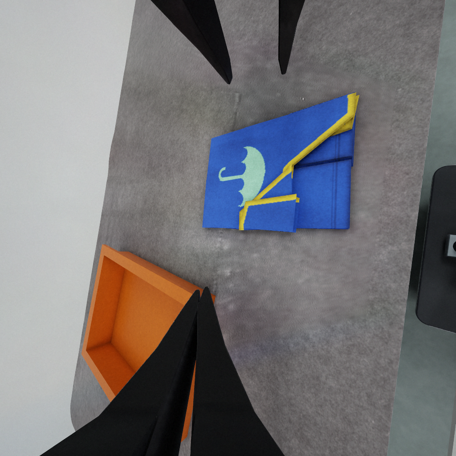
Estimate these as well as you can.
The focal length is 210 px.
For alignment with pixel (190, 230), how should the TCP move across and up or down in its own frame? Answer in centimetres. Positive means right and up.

-6.0, -12.4

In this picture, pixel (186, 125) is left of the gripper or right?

left

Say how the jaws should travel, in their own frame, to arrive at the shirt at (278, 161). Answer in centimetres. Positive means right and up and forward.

8.5, 2.2, 21.8

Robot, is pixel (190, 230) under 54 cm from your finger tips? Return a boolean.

True

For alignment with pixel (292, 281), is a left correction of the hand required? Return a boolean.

False

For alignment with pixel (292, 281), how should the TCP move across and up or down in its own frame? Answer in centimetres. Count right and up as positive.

10.1, -11.5

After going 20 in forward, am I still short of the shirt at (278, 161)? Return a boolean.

False

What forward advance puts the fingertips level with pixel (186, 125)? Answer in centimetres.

42.9

